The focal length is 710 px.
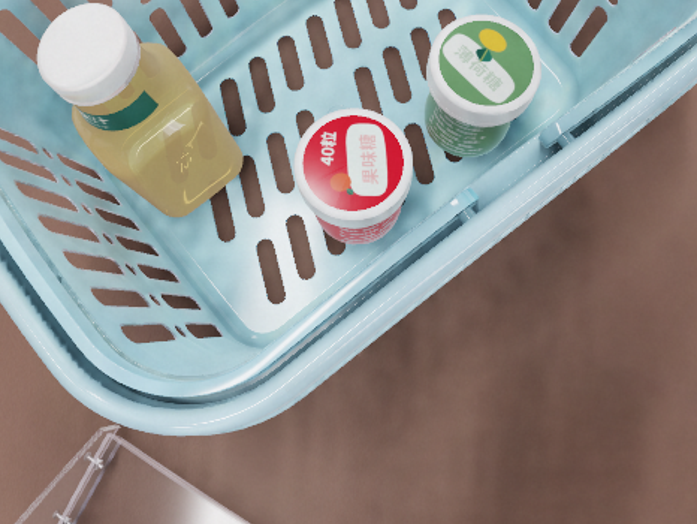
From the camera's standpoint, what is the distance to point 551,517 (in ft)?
1.25

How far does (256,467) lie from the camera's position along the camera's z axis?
391 millimetres

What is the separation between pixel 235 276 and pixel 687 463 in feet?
0.96

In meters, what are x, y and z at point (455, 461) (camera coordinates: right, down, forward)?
(0.061, 0.113, 0.388)

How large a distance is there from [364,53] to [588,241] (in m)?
0.17

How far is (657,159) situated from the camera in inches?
16.13

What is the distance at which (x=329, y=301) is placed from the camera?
0.22m

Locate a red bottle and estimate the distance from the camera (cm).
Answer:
(368,171), 32.4 cm

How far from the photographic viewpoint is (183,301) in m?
0.41

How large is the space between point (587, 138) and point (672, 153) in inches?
8.83

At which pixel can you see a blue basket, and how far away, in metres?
(364, 292), 0.236 metres

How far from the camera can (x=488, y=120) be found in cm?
33.4

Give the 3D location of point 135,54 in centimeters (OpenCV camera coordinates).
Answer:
(-8.3, -8.3, 26.5)

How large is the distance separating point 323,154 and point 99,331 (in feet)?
0.45

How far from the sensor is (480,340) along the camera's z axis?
397 mm

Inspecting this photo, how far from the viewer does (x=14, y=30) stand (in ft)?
1.44
